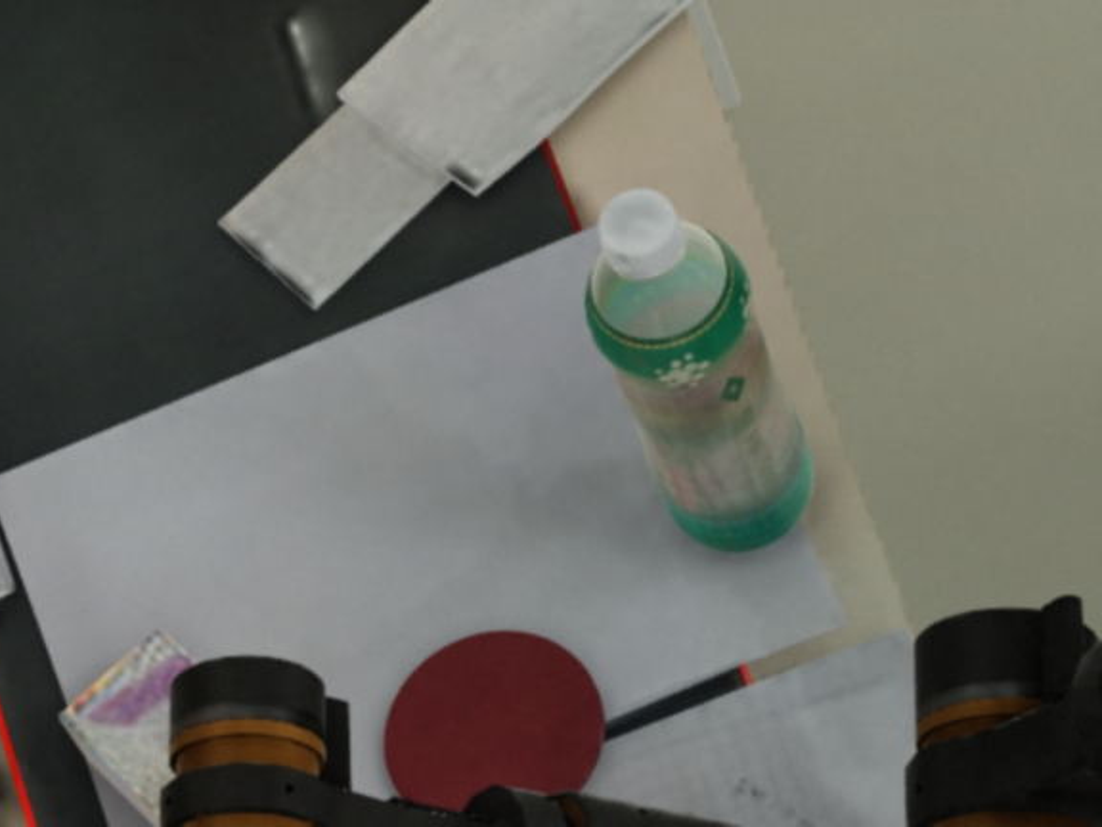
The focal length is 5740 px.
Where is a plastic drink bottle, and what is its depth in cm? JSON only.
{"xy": [701, 311], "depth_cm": 210.9}
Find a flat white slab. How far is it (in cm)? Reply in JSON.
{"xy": [377, 167], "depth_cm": 238.6}
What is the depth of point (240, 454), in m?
2.337
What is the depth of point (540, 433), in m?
2.307
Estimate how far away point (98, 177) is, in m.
2.422
